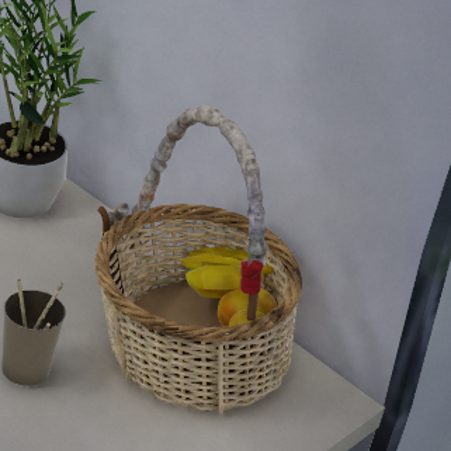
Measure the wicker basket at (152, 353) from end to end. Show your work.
Actual size ≈ 22.5 cm
Edges: (150, 166), (244, 405)
Apparent size = √((244 - 150)² + (405 - 166)²) = 257 px
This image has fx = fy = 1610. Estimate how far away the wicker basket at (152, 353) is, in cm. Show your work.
Distance from the camera = focal length · actual size / apparent size = 1610 · 22.5 / 257 = 141.0 cm
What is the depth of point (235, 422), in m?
1.396
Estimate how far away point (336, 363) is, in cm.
145.7
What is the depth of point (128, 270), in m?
1.452
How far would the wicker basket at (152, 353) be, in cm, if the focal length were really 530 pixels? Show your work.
Distance from the camera = focal length · actual size / apparent size = 530 · 22.5 / 257 = 46.4 cm
